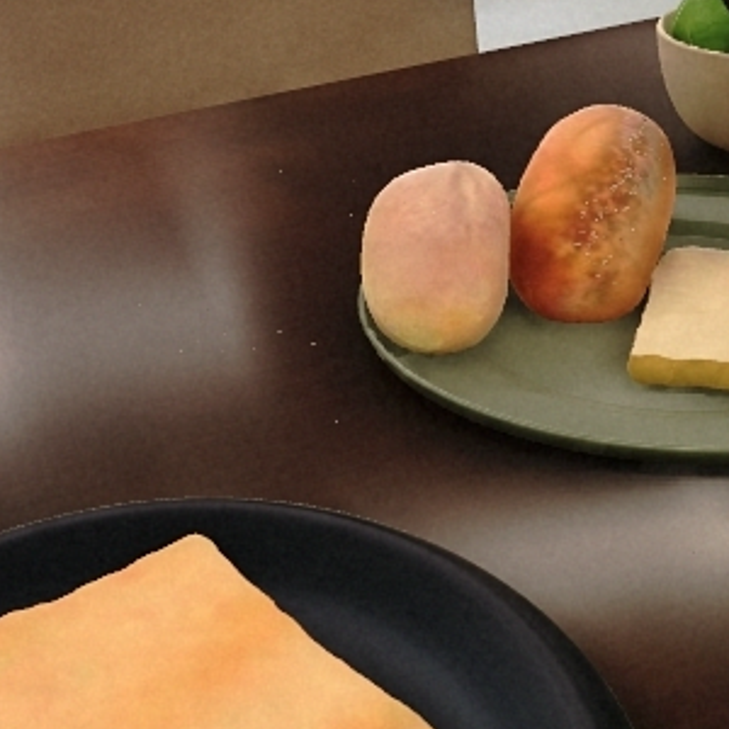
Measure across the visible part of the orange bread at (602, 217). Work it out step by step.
Physical size: about 6.8 cm
Opposite edges: (515, 194), (665, 235)
Size in the image = sqrt((665 - 515)^2 + (235 - 194)^2) = 156 px
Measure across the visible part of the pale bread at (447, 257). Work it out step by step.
Physical size: about 6.1 cm
Opposite edges: (362, 257), (507, 257)
Size in the image = 507 - 362 = 145 px
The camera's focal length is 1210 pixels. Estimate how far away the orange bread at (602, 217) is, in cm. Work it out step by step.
Distance from the camera = focal length * physical size / size in the image = 1210 * 6.8 / 156 = 52.7 cm
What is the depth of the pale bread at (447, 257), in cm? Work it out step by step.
Distance from the camera = focal length * physical size / size in the image = 1210 * 6.1 / 145 = 50.9 cm
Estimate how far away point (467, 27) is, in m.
1.256
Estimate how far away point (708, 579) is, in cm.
38.0
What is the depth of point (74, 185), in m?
0.764
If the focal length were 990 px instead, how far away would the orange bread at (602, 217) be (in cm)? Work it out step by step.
Distance from the camera = focal length * physical size / size in the image = 990 * 6.8 / 156 = 43.2 cm
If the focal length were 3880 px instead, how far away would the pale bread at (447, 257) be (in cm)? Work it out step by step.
Distance from the camera = focal length * physical size / size in the image = 3880 * 6.1 / 145 = 163.2 cm
